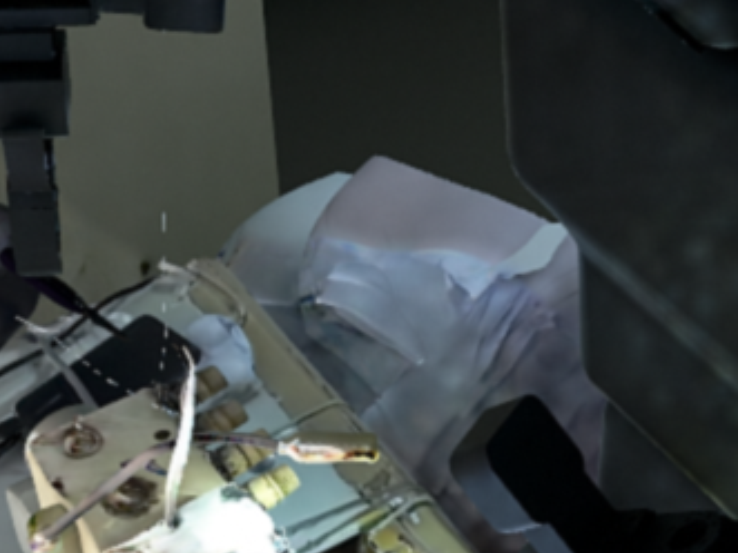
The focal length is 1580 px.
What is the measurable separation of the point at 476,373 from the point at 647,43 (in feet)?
1.530

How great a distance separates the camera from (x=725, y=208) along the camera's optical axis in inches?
31.39

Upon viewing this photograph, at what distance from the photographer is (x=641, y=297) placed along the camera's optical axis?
37.15 inches

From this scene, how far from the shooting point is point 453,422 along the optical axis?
1253 millimetres

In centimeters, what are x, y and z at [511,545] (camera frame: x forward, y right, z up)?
(134.7, 12.2, -22.9)

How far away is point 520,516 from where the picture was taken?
0.707m

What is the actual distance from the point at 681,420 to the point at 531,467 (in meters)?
0.300

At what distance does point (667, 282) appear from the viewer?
88.2 centimetres

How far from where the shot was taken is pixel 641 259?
0.898 meters

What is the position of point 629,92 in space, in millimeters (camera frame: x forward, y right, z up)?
(828, 138, 97)

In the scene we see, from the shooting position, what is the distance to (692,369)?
94.4 cm

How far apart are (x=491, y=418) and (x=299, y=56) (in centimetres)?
225.7

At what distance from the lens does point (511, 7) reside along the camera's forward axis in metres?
0.898

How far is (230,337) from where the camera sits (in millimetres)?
1252

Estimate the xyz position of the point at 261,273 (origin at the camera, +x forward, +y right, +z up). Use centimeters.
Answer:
(145.0, -9.6, 0.3)
